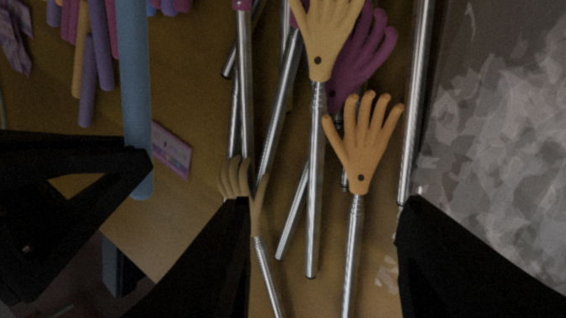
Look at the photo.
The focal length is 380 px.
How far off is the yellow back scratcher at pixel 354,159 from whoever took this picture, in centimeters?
approximately 21.8 cm
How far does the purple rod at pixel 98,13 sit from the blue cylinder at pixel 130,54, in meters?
approximately 0.206 m
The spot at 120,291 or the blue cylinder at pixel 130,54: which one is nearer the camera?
the blue cylinder at pixel 130,54
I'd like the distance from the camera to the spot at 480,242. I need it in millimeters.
approximately 65 mm
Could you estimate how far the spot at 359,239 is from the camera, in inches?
approximately 9.4 in
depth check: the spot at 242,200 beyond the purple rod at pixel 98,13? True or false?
false
